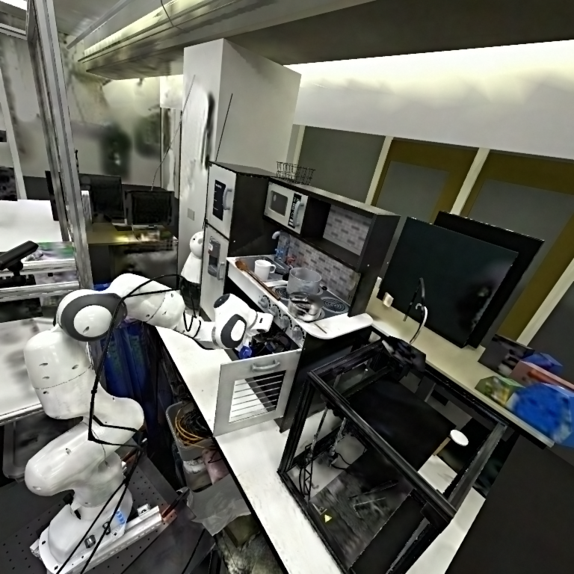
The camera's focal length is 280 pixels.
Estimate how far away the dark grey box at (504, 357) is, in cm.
99.1
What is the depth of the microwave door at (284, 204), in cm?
120.0
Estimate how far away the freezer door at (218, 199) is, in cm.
129.0
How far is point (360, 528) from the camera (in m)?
0.82
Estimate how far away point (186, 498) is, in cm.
96.7
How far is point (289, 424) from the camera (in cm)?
113.8
